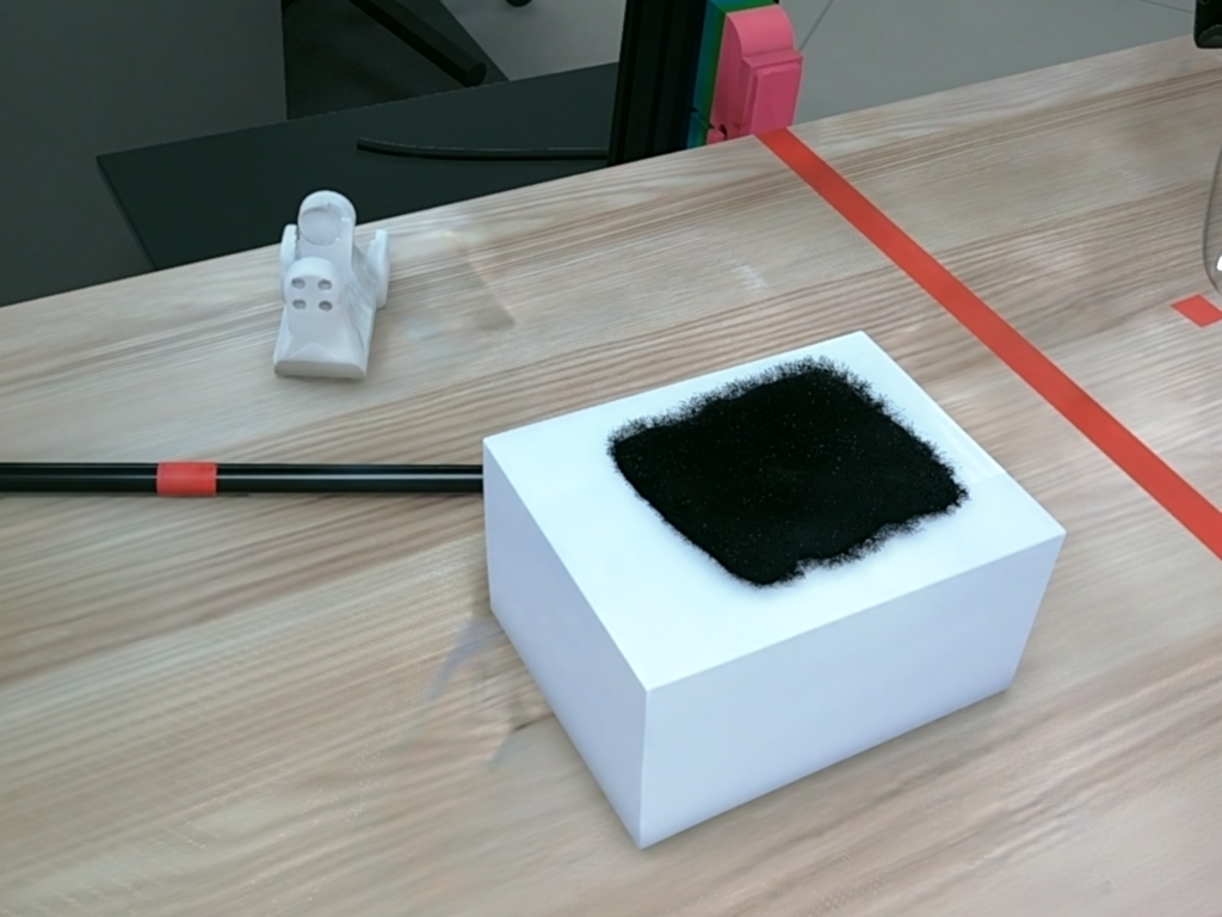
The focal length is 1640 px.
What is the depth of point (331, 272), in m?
0.62
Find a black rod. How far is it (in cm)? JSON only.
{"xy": [155, 473], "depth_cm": 59.9}
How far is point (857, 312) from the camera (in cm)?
73.0
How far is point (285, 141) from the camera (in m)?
1.21
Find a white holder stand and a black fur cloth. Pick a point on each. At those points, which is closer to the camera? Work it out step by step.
White holder stand: pixel (319, 290), depth ≈ 62.1 cm
Black fur cloth: pixel (820, 451), depth ≈ 53.2 cm
Comparison: 53.2 < 62.1
Closer: black fur cloth
